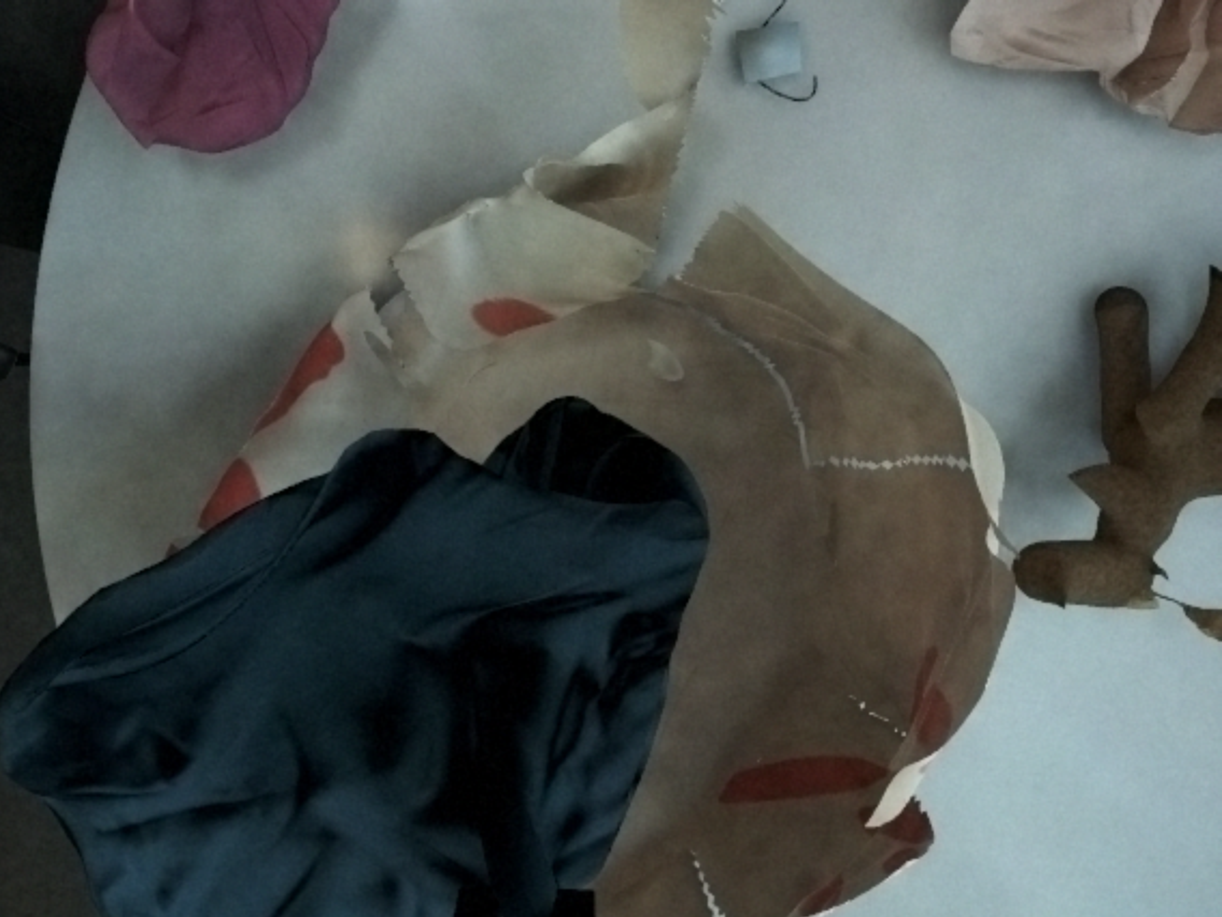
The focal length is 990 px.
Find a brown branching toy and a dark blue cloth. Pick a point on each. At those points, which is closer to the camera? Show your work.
Brown branching toy: at (1141, 511), depth ~ 48.0 cm
Dark blue cloth: at (325, 801), depth ~ 18.8 cm
Compare the depths: 18.8 < 48.0
Answer: dark blue cloth
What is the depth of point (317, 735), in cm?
17.5
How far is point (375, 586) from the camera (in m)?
0.167
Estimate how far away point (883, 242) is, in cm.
51.5
